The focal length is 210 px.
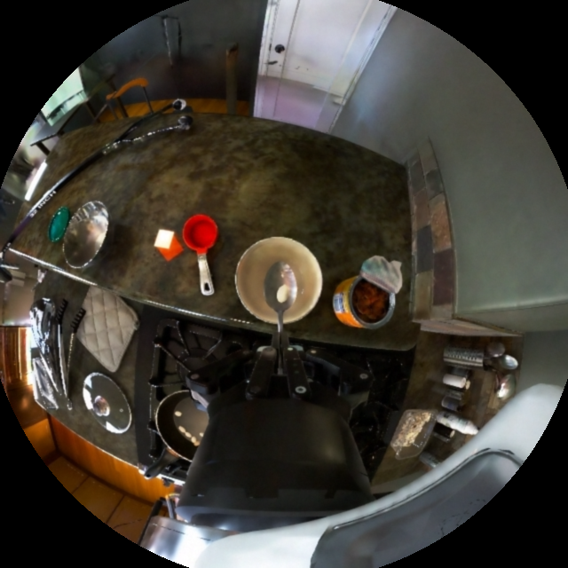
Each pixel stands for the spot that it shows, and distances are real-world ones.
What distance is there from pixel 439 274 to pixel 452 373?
1.908 ft

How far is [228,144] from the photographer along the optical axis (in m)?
0.352

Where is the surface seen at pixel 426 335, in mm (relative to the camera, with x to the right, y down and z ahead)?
(476, 171, 561)

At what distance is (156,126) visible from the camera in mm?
335

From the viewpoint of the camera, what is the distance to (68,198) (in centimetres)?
27.6

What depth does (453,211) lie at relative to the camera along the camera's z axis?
27.3cm

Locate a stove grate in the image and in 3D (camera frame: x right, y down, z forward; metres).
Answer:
(400, 374), at (0.335, 0.261, 0.487)

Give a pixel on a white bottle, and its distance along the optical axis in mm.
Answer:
[448, 420], 468 mm

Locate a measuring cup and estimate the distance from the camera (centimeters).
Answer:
(201, 233), 31.0 centimeters

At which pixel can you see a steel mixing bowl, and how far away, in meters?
(82,241), 0.259 meters

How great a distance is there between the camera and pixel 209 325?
0.457 meters

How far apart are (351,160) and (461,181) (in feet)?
0.805

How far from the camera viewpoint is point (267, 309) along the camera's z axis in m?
0.299

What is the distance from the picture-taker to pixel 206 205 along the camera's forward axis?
32.7 centimetres

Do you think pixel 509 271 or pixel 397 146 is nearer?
pixel 509 271

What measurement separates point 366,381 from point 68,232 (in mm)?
492

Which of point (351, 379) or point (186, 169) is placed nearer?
point (351, 379)

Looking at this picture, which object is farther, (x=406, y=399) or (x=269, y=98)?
(x=269, y=98)

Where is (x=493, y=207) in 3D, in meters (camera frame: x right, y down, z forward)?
(0.323, -0.118, 0.182)

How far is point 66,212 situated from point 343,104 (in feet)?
5.842

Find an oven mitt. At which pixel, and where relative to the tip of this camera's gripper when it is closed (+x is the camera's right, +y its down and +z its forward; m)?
(119, 326), offset (-0.423, 0.050, 0.199)

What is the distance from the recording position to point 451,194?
27.8cm
